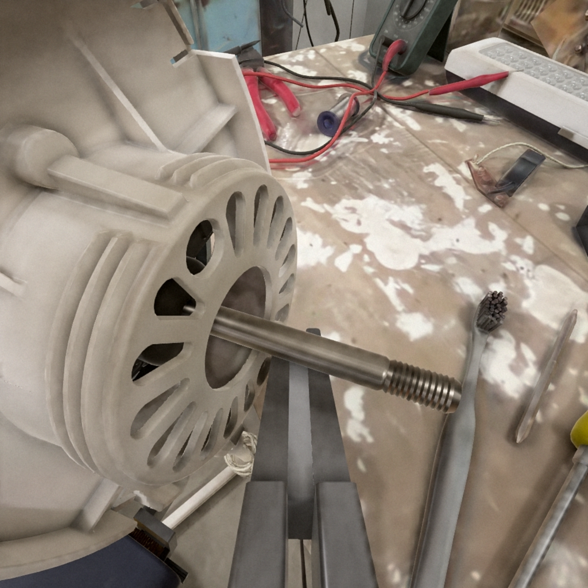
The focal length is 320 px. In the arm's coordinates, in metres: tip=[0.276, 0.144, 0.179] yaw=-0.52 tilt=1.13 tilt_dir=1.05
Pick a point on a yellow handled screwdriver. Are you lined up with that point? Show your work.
Yellow handled screwdriver: pixel (581, 465)
Spot straight below the gripper: (296, 420)
Error right in the picture: about 0.154 m
Error up in the picture: about -0.026 m
Picture right, in the arm's axes = (cos(yaw), sin(yaw)) = (cos(-0.52), sin(-0.52)) = (0.868, -0.497)
Picture up, in the arm's axes = (-sin(yaw), cos(yaw)) = (0.497, 0.868)
Move = error right * picture right + error up * picture up = 0.154 * (0.868, -0.497) + (-0.026) * (0.497, 0.868) = (0.121, -0.099) m
Goal = tip + move = (0.276, 0.144) + (0.121, -0.099) = (0.397, 0.045) m
Length of the move = sqrt(0.121^2 + (-0.099)^2) = 0.156 m
Lined up (within 0.02 m)? 0.156 >= 0.02, so no
